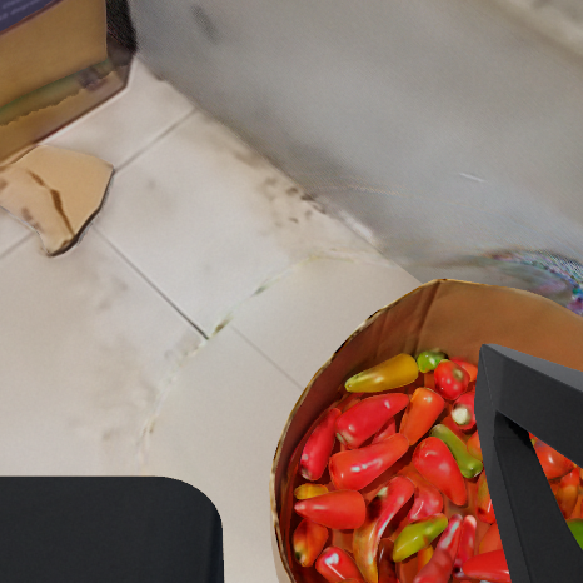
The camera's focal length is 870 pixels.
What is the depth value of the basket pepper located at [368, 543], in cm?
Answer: It's 80.5 cm away.
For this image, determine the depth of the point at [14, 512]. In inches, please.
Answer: Roughly 3.0 in.
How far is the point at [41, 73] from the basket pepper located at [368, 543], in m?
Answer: About 0.834 m apart.
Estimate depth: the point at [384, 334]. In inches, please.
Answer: 33.8 in.
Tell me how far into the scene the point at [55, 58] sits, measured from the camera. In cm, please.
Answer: Maybe 123.8 cm.
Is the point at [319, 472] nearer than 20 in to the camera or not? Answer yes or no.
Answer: no
